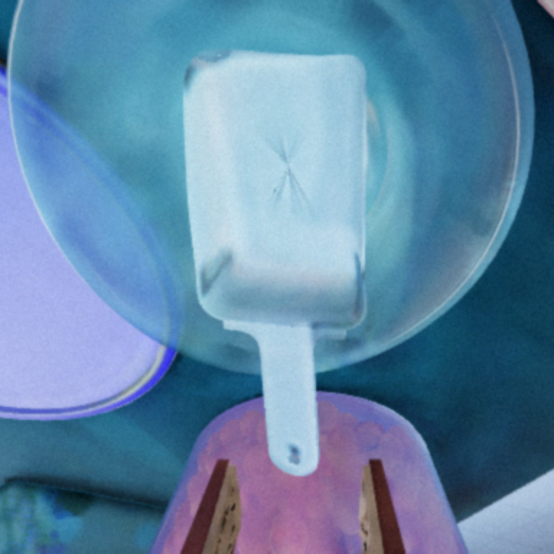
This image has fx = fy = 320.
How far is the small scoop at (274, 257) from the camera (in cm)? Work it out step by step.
Real span ≈ 14.3 cm
Opposite edges: (274, 53), (274, 464)
Span in the image = 464 − 53 = 411 px
Distance = focal length × real span / span in the image = 320 × 14.3 / 411 = 11.1 cm
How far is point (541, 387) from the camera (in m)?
0.198
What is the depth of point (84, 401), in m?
0.195
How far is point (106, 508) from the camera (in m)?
0.256
